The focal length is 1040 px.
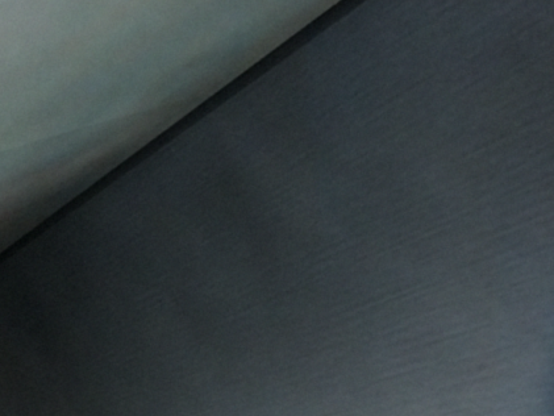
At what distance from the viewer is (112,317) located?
194 millimetres

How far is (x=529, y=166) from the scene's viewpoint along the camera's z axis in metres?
0.12

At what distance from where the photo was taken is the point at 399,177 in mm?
136

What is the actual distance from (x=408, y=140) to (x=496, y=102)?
0.01 meters

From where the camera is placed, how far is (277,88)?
5.90 inches

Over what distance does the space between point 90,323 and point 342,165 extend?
0.08 meters

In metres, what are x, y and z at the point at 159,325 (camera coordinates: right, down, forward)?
(-0.021, 0.021, 0.183)

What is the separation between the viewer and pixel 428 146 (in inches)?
5.20

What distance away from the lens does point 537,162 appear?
121mm

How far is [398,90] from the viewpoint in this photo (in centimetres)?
13.4

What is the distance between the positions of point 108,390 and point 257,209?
2.48 inches

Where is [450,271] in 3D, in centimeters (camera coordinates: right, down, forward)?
(2.2, 0.8, 13.3)

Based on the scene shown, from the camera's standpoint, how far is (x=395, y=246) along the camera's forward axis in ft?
0.46

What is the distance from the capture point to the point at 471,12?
12.4 centimetres

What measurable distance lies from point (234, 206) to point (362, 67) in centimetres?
3.5

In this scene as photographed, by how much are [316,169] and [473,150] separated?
0.03m

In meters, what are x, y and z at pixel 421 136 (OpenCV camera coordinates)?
(0.018, -0.009, 0.132)
